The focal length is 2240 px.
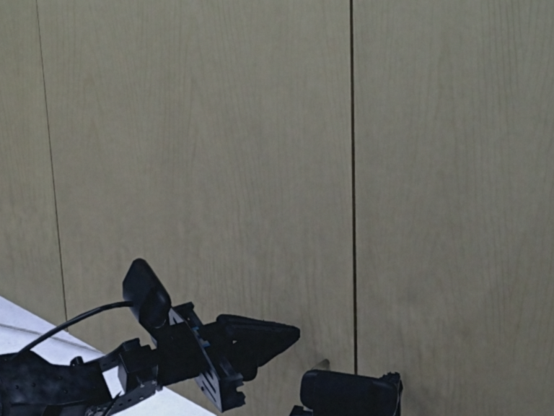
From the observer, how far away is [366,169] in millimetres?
2120

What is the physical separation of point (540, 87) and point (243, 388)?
621 mm

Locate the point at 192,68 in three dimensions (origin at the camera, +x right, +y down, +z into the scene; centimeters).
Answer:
(-8.5, -14.0, 224.4)

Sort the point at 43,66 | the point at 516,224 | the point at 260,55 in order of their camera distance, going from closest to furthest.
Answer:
the point at 516,224 → the point at 260,55 → the point at 43,66

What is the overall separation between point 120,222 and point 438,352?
45.1 cm

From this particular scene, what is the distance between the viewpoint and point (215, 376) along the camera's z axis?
2166mm

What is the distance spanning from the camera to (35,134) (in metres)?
2.488

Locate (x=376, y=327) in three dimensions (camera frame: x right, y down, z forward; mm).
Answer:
(98, 117, 2203)

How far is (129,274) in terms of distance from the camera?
85.77 inches

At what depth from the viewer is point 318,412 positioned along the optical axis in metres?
2.019

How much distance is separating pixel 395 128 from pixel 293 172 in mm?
164

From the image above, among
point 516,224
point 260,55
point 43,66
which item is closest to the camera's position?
point 516,224

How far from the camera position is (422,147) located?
205.5cm

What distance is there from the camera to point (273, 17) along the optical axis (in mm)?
2127

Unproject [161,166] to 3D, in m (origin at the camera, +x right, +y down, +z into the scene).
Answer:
(-0.121, -0.043, 2.345)

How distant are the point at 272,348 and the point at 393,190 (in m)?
0.239

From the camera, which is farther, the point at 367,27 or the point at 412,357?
the point at 412,357

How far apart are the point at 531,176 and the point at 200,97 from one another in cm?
42.1

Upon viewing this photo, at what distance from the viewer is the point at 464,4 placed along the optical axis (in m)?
1.945

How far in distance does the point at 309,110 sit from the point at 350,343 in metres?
0.253

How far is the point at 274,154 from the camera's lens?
220.8cm

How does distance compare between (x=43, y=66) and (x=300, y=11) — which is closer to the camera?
(x=300, y=11)

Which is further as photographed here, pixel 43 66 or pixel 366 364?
pixel 43 66
